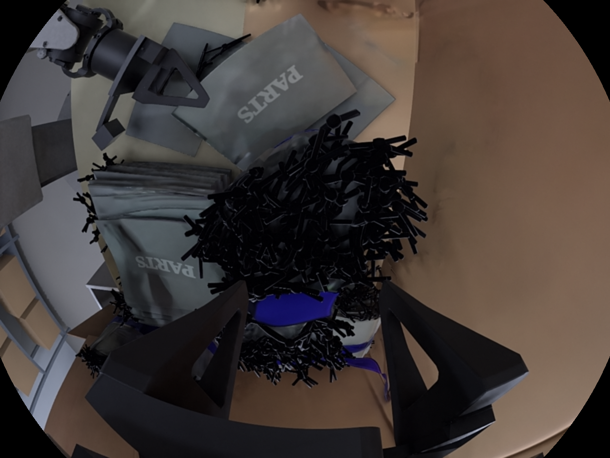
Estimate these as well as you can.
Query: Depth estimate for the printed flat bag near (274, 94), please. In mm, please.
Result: 239mm.
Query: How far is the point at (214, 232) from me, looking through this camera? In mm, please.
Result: Looks like 150mm.
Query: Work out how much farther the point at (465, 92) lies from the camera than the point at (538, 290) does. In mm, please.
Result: Estimated 58mm.
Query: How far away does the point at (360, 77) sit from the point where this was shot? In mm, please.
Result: 269mm.
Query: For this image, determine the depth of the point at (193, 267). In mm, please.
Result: It's roughly 250mm from the lens.
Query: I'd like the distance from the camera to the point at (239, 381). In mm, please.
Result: Estimated at 434mm.
